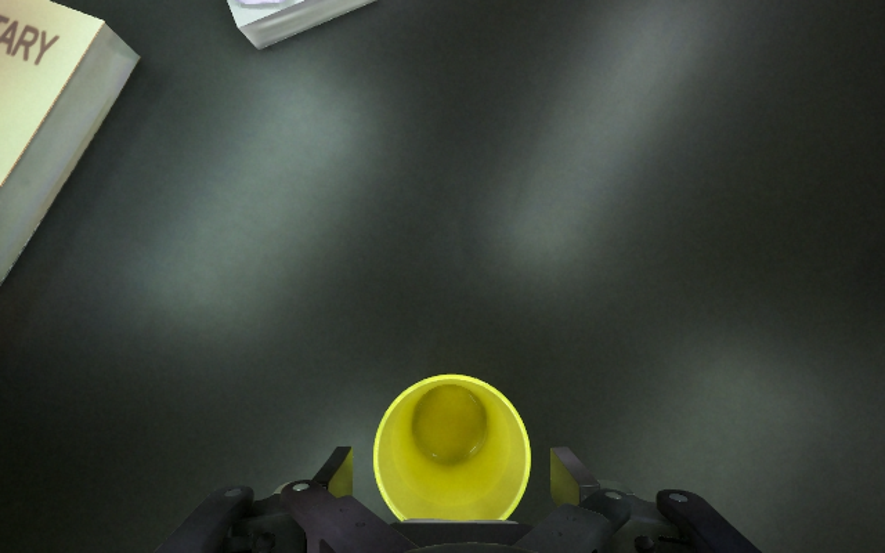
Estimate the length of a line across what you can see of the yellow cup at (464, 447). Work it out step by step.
Real span ≈ 7.7 cm
Edges: (373, 447), (529, 447)
Span in pixels = 529 - 373 = 156 px
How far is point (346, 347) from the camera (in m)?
0.291
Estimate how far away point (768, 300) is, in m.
0.295
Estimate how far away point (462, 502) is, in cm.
22.4
